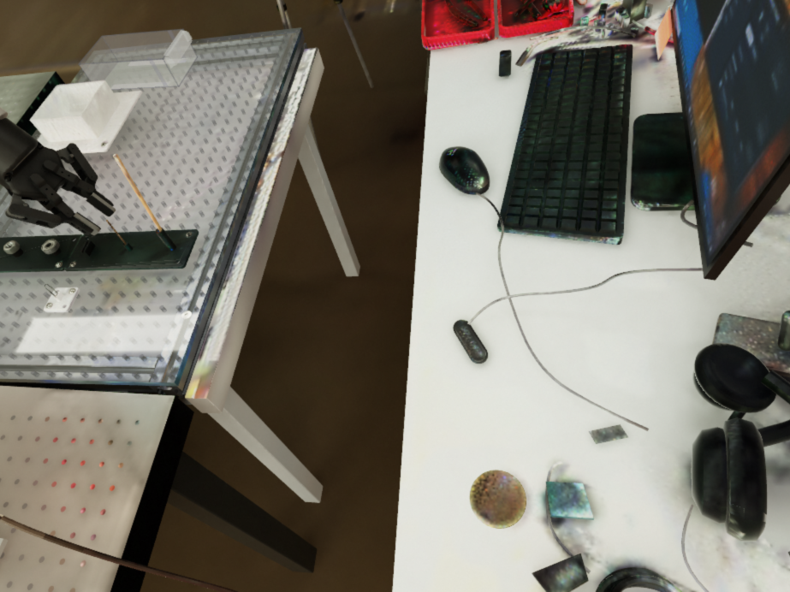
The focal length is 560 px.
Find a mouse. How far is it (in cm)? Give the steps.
Location: (461, 176)
Endpoints: (450, 183), (480, 157)
Apparent size = √((480 − 450)² + (183 − 157)²) = 40 px
True size ≈ 6.1 cm
Distance from the camera = focal length × true size ÷ apparent size = 560 × 6.1 ÷ 40 = 85.4 cm
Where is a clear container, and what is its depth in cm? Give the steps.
Location: (155, 68)
Endpoints: (78, 62), (197, 57)
Apparent size = √((197 − 78)² + (62 − 57)²) = 119 px
True size ≈ 22.7 cm
Distance from the camera = focal length × true size ÷ apparent size = 560 × 22.7 ÷ 119 = 106.8 cm
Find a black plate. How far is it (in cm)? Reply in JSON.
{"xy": [113, 255], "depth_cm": 83.7}
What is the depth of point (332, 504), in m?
1.315
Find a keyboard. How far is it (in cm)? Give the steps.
Location: (558, 127)
Endpoints: (517, 139), (628, 144)
Apparent size = √((628 − 517)² + (144 − 139)²) = 111 px
True size ≈ 16.9 cm
Distance from the camera = focal length × true size ÷ apparent size = 560 × 16.9 ÷ 111 = 85.3 cm
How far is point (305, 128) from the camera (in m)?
1.066
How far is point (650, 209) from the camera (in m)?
0.784
